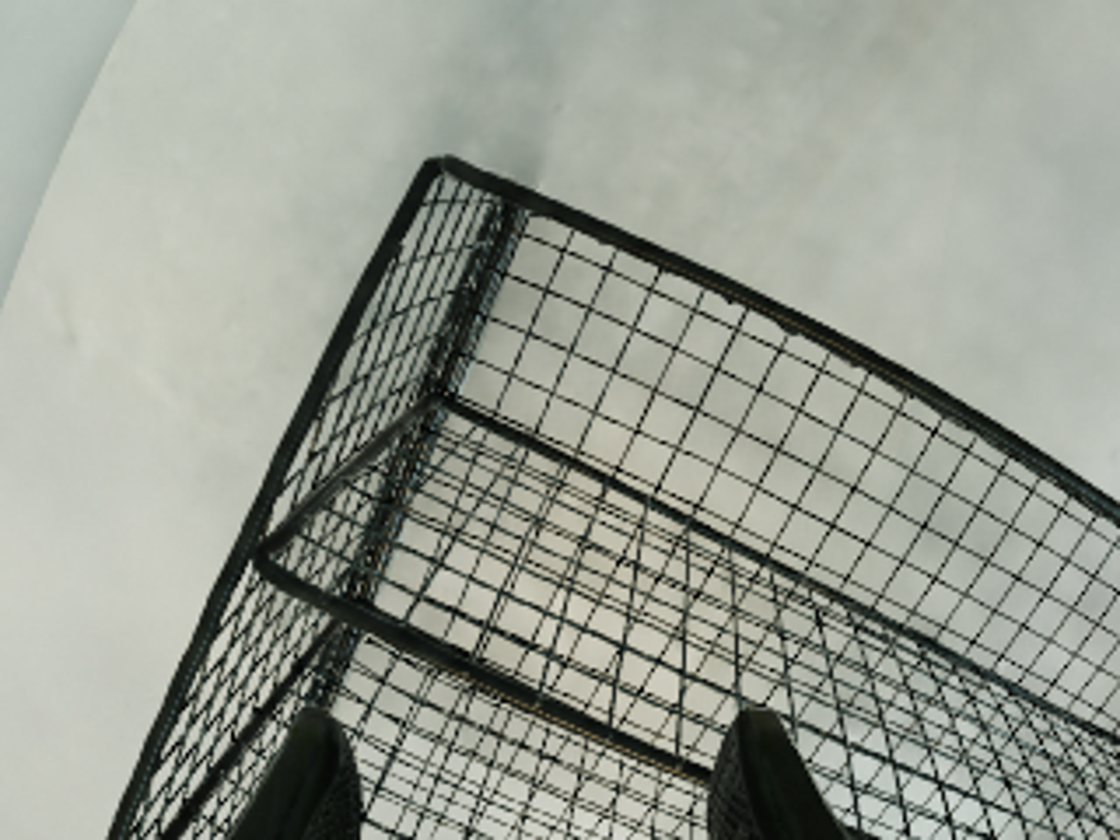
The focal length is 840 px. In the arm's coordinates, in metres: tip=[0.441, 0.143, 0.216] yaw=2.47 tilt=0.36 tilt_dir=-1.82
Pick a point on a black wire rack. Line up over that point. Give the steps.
Black wire rack: at (491, 680)
Where the gripper would land: (618, 421)
Gap right in the picture ≈ -0.011 m
Gap up in the picture ≈ -0.007 m
Picture right, in the arm's axes = (cos(yaw), sin(yaw)) = (cos(2.47), sin(2.47)) = (-0.783, 0.622)
Picture up, in the arm's axes = (-sin(yaw), cos(yaw)) = (-0.622, -0.783)
Move = gap right × picture right + gap up × picture up = -0.011 × (-0.783, 0.622) + (-0.007) × (-0.622, -0.783) = (0.013, -0.001) m
New position = tip + move = (0.441, 0.143) + (0.013, -0.001) = (0.454, 0.142) m
Length of the move = √(0.013² + (-0.001)²) = 0.013 m
Already lined up (within 0.02 m)? 0.013 < 0.02, so yes
